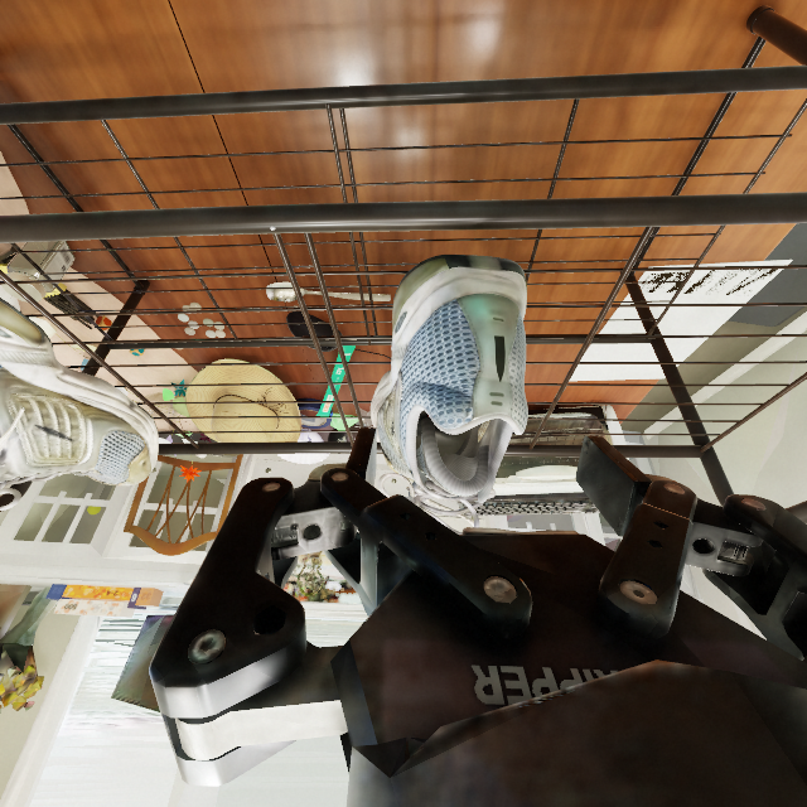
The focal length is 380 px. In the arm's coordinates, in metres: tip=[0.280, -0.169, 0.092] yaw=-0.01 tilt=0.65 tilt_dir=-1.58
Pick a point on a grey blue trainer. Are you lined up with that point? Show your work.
Grey blue trainer: pixel (472, 397)
Where the gripper would land, going straight down: (469, 419)
Error right in the picture ≈ 0.001 m
Error up in the picture ≈ 0.006 m
Picture right, in the arm's axes = (cos(yaw), sin(yaw)) = (cos(-0.01), sin(-0.01)) = (1.000, -0.010)
Picture up, in the arm's axes = (-sin(yaw), cos(yaw)) = (0.010, 1.000)
Move = error right * picture right + error up * picture up = 0.001 * (1.000, -0.010) + 0.006 * (0.010, 1.000) = (0.001, 0.006) m
Target = tip + move = (0.280, -0.169) + (0.001, 0.006) = (0.281, -0.163) m
Distance to move = sqrt(0.001^2 + 0.006^2) = 0.006 m
Lined up (within 0.02 m)? 0.006 < 0.02, so yes
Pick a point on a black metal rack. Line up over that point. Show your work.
Black metal rack: pixel (574, 90)
Where the gripper would land, going straight down: (469, 419)
Error right in the picture ≈ 0.090 m
Error up in the picture ≈ 0.043 m
Picture right, in the arm's axes = (cos(yaw), sin(yaw)) = (cos(-0.01), sin(-0.01)) = (1.000, -0.010)
Picture up, in the arm's axes = (-sin(yaw), cos(yaw)) = (0.010, 1.000)
Move = error right * picture right + error up * picture up = 0.090 * (1.000, -0.010) + 0.043 * (0.010, 1.000) = (0.090, 0.042) m
Target = tip + move = (0.280, -0.169) + (0.090, 0.042) = (0.370, -0.127) m
Distance to move = sqrt(0.090^2 + 0.042^2) = 0.099 m
Lined up already (within 0.02 m)? 0.099 >= 0.02, so no
